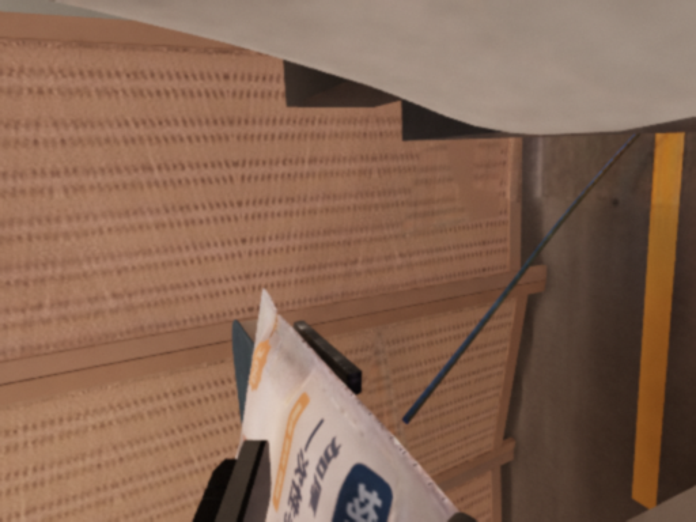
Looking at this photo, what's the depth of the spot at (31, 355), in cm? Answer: I'd say 64.5 centimeters.
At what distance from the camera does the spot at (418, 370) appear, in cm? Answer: It's 95.4 centimeters away.
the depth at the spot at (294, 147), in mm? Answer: Estimated at 750 millimeters.
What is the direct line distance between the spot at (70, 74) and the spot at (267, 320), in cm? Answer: Best guess: 53.1 centimeters.
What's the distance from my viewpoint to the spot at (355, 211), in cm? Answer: The spot at (355, 211) sits about 81.2 centimeters away.
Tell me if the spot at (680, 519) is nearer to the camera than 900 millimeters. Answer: yes
